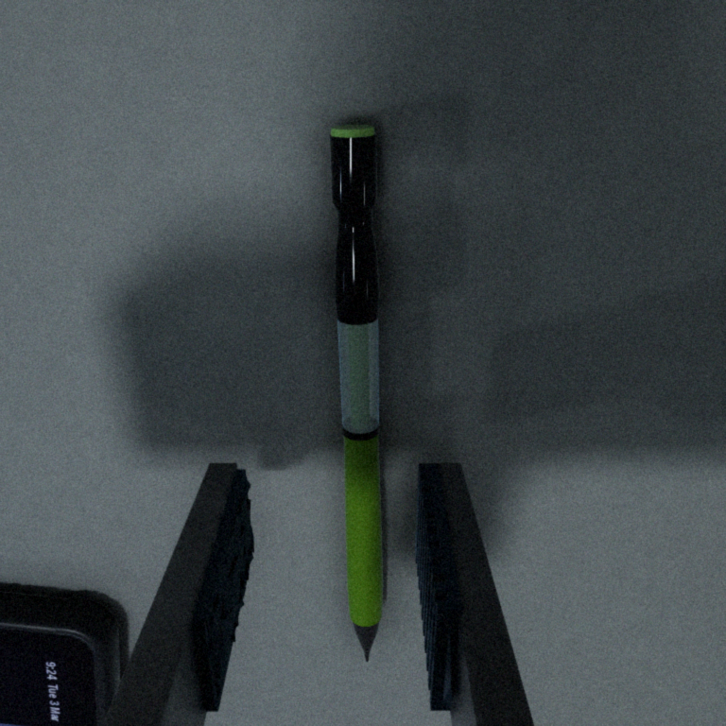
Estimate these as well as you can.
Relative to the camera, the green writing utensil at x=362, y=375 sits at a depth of fifteen centimetres.
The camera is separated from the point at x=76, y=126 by fourteen centimetres.
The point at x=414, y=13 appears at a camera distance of thirteen centimetres.
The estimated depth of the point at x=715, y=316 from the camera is fifteen centimetres.
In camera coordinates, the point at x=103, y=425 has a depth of seventeen centimetres.
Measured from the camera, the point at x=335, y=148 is thirteen centimetres away.
